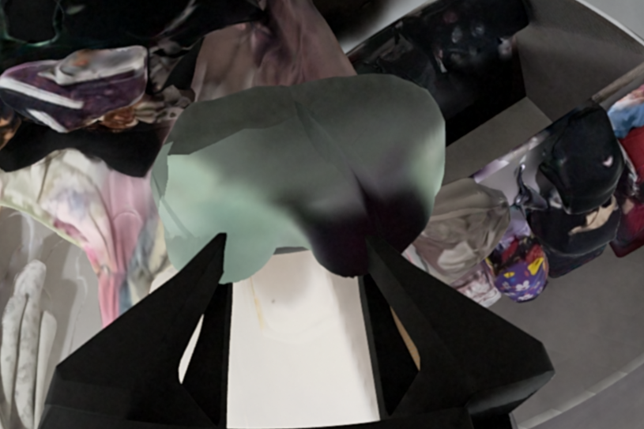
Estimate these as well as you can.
**Please estimate how far the purple garment @ (88, 75) lies ahead of the gripper tips along its pointing axis.**
27.4 centimetres ahead.

**Sideways distance, fingertips to the purple garment @ (88, 75)?**
About 23.6 centimetres left.

